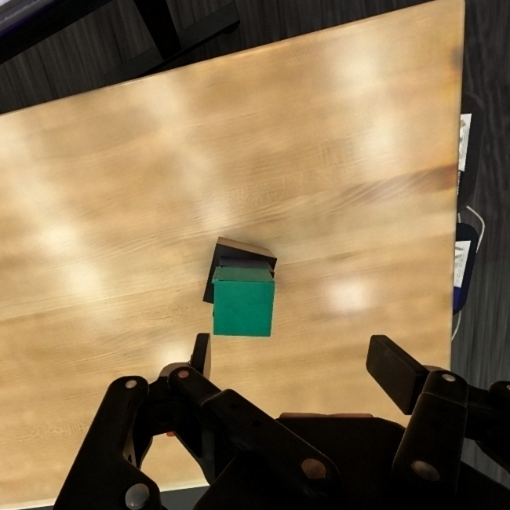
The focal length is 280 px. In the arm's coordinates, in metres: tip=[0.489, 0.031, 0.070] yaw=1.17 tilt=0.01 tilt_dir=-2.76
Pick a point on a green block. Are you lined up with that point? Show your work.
Green block: at (235, 316)
Where the gripper would land: (266, 292)
Error right in the image ≈ -0.028 m
Error up in the image ≈ -0.005 m
Image right, in the arm's axes = (cos(yaw), sin(yaw)) = (cos(1.17), sin(1.17)) = (0.390, 0.921)
Image up, in the arm's axes = (-sin(yaw), cos(yaw)) = (-0.921, 0.390)
Move = error right × image right + error up × image up = -0.028 × (0.390, 0.921) + (-0.005) × (-0.921, 0.390) = (-0.006, -0.028) m
New position = tip + move = (0.489, 0.031) + (-0.006, -0.028) = (0.483, 0.003) m
Length of the move = √((-0.006)² + (-0.028)²) = 0.029 m
Lined up (within 0.02 m)? 0.029 ≥ 0.02, so no
